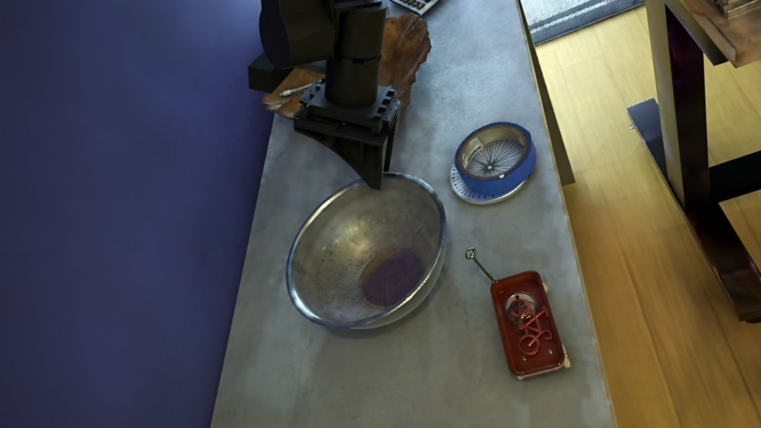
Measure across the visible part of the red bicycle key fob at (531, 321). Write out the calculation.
True size ≈ 5.3 cm
Edge pixels: (526, 299), (538, 352)
Size in the image = √((538 - 526)² + (352 - 299)²) = 54 px
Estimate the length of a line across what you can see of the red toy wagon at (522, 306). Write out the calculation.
True size ≈ 5.0 cm
Edge pixels: (496, 316), (546, 297)
Size in the image = √((546 - 496)² + (316 - 297)²) = 53 px
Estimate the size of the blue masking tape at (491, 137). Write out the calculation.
True size ≈ 9.2 cm
Edge pixels: (460, 176), (532, 140)
Size in the image = √((532 - 460)² + (176 - 140)²) = 80 px
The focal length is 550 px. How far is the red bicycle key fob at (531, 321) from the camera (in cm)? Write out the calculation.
Distance from the camera = focal length × true size / size in the image = 550 × 5.3 / 54 = 54.0 cm
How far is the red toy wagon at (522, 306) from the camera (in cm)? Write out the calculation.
Distance from the camera = focal length × true size / size in the image = 550 × 5.0 / 53 = 51.9 cm
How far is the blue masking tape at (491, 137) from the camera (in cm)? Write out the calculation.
Distance from the camera = focal length × true size / size in the image = 550 × 9.2 / 80 = 63.2 cm
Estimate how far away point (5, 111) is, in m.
0.535
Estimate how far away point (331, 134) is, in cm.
58.5
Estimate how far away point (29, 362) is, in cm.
48.9
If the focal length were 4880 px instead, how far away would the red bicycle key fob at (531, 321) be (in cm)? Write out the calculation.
Distance from the camera = focal length × true size / size in the image = 4880 × 5.3 / 54 = 479.0 cm
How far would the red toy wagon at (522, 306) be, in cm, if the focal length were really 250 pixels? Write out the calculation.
Distance from the camera = focal length × true size / size in the image = 250 × 5.0 / 53 = 23.6 cm
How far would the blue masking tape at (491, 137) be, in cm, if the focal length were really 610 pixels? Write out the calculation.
Distance from the camera = focal length × true size / size in the image = 610 × 9.2 / 80 = 70.2 cm
